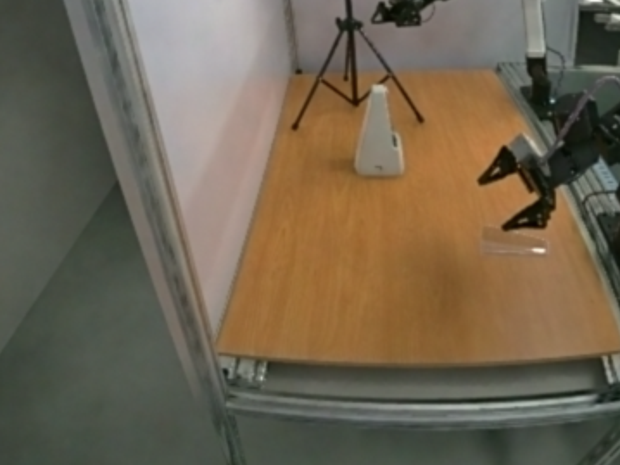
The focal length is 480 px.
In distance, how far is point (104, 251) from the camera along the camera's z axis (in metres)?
2.068

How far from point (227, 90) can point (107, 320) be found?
129.3 centimetres

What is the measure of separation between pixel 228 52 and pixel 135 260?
143.0 cm

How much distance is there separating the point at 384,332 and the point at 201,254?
0.322m

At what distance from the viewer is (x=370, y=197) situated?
3.421 ft

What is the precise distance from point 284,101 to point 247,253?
2.205 ft

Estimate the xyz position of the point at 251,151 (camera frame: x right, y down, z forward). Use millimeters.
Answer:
(-124, -173, 1010)

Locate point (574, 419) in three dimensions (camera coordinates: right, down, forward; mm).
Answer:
(450, 312, 688)

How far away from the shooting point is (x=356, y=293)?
0.844 metres

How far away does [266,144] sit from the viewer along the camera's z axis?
118.2cm

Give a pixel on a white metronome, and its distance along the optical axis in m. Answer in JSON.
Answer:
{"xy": [377, 159], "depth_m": 1.078}

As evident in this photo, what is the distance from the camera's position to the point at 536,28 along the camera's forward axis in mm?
1153

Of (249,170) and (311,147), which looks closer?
(249,170)

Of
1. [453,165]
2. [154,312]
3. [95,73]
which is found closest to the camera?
[95,73]

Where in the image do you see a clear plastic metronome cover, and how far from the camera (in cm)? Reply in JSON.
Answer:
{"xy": [491, 237], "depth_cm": 91.6}

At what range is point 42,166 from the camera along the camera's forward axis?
1.818m

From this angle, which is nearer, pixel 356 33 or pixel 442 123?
pixel 442 123

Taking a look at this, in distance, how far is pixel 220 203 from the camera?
0.789m

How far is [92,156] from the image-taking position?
2.233 m
